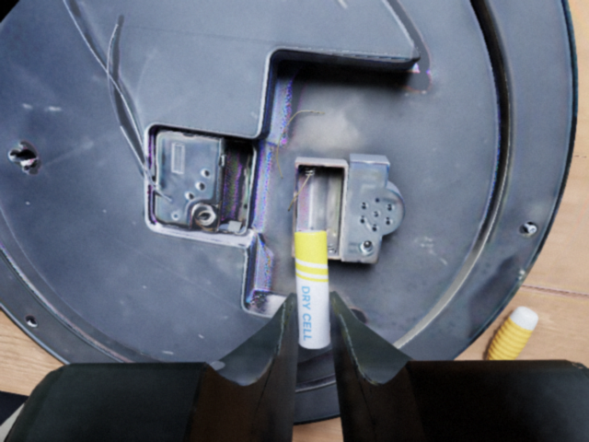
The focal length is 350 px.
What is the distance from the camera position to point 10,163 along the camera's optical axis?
193 mm

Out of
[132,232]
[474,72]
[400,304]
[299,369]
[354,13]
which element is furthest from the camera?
[299,369]

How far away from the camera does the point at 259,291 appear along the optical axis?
22.6 centimetres

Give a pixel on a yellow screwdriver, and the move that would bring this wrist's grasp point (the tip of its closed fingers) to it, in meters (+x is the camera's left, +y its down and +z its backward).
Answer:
(502, 346), offset (-0.140, 0.060, -0.099)

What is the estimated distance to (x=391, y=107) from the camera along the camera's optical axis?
0.182 meters

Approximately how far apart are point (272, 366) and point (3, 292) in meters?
0.265

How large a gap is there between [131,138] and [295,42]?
0.097 meters

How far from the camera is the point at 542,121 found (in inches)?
6.97

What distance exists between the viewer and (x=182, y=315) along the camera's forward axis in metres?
0.215

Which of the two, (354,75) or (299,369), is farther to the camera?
(299,369)

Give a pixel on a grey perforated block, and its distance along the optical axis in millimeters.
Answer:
(352, 215), 188 millimeters

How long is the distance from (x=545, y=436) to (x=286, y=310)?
0.095 m

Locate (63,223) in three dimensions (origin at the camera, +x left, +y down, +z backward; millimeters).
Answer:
(135, 1, -202)

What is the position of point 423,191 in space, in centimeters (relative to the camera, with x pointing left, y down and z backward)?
(-7.3, -1.6, -19.5)

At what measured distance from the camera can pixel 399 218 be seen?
18.6cm

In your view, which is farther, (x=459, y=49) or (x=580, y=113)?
(x=580, y=113)

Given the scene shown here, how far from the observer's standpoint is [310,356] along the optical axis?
21.5cm

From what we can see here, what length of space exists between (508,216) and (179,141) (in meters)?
0.186

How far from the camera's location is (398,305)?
0.221 metres
